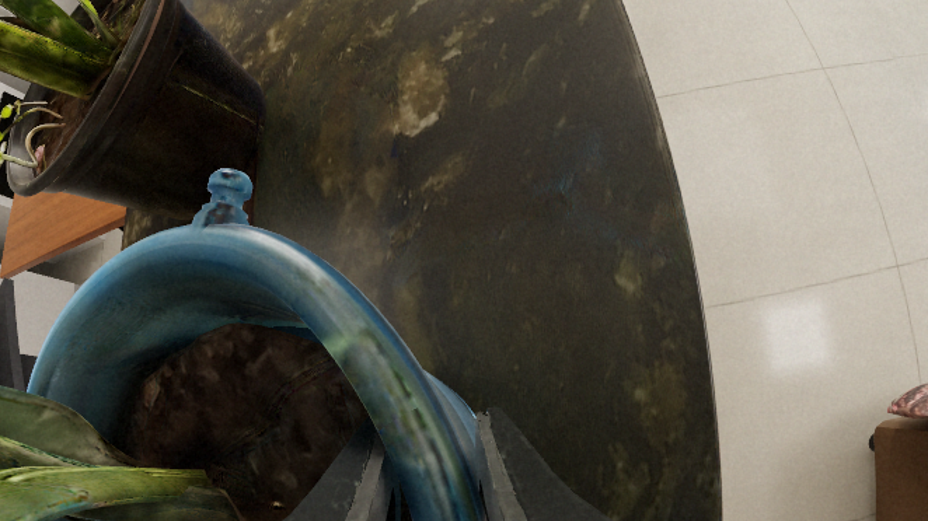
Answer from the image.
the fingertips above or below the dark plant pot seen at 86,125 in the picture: below
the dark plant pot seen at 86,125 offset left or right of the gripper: left: 14.1 cm
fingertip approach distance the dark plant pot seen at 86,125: 11.3 cm
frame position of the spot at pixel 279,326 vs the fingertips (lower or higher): higher
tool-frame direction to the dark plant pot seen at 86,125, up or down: up
